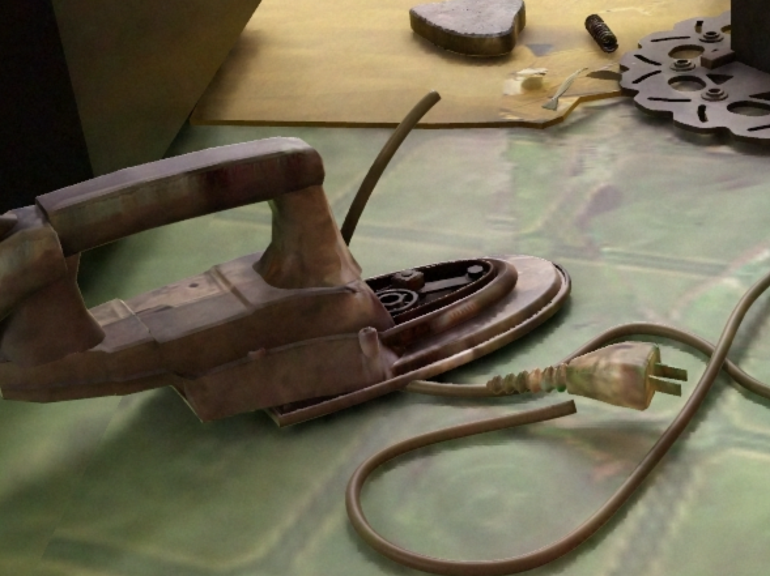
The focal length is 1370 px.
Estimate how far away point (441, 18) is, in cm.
109.8
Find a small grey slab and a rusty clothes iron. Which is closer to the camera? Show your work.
Small grey slab: at (496, 18), depth ≈ 108.8 cm
Rusty clothes iron: at (241, 348), depth ≈ 63.1 cm
Compare the depths: 63.1 < 108.8
Closer: rusty clothes iron
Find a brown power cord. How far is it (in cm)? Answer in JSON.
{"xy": [595, 372], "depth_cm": 61.5}
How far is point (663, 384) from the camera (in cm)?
61.2
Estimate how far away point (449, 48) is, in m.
1.081
